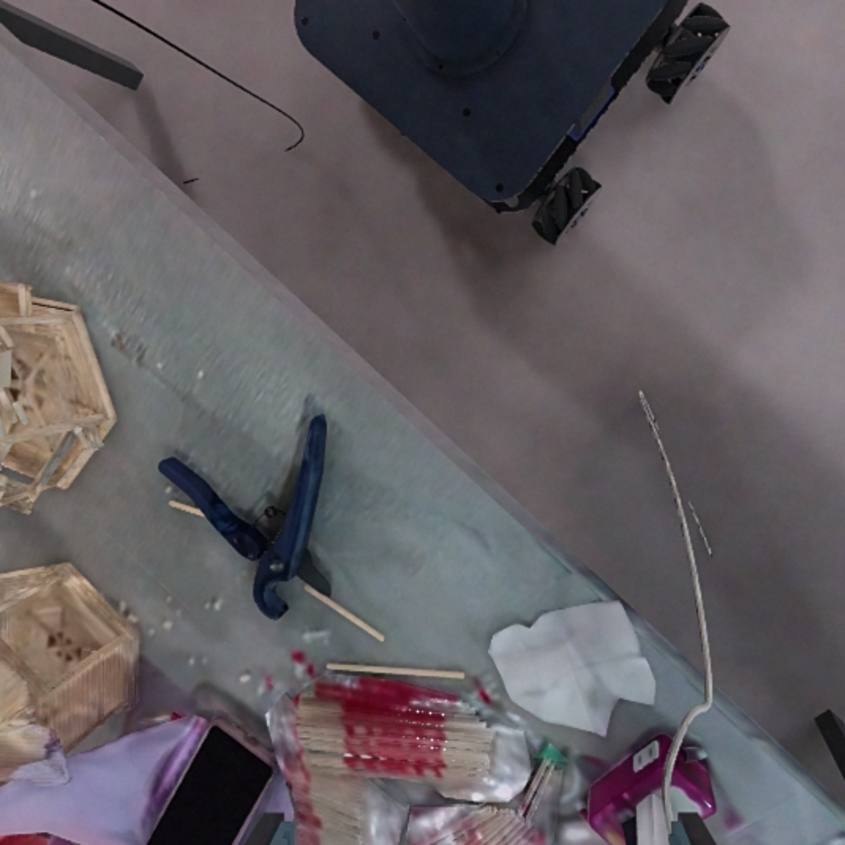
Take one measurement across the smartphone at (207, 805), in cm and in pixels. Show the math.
Actual size ≈ 8.5 cm
Opposite edges: (173, 786), (246, 826)
Size in pixels = sqrt((246 - 173)^2 + (826 - 786)^2) = 83 px
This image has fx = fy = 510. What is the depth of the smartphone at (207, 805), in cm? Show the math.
Depth = focal length * actual size / size in pixels = 510 * 8.5 / 83 = 52.2 cm
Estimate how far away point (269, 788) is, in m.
0.52
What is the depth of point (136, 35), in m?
1.15
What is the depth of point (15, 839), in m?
0.61
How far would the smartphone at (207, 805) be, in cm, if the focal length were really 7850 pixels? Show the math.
Depth = focal length * actual size / size in pixels = 7850 * 8.5 / 83 = 803.9 cm
